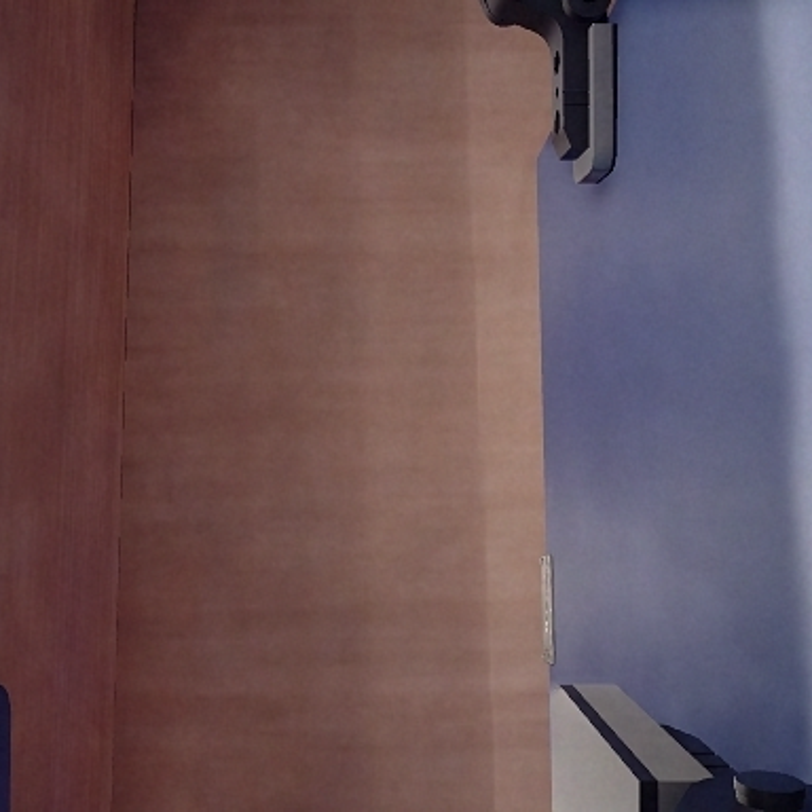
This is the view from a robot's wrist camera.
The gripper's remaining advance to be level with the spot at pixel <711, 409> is 2.9 inches.
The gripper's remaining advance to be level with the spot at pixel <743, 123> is 2.3 inches.
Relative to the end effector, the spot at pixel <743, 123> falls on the right.
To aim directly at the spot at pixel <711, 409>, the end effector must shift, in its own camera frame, up.
